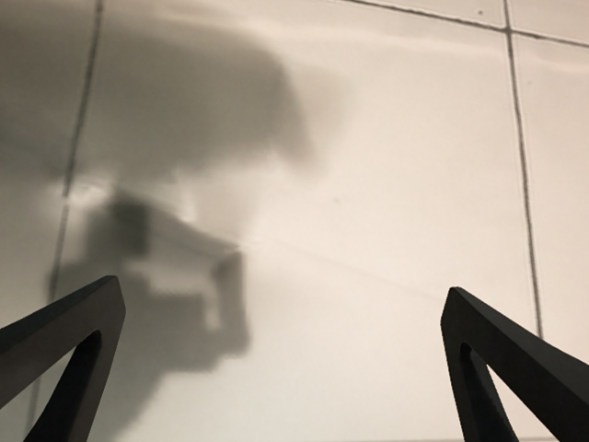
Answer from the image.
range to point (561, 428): 7 cm.
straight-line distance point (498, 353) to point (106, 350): 9 cm.
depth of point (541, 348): 8 cm.
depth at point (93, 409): 10 cm.
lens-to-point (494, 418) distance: 10 cm.
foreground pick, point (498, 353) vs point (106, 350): Point (498, 353).
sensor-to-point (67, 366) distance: 10 cm.
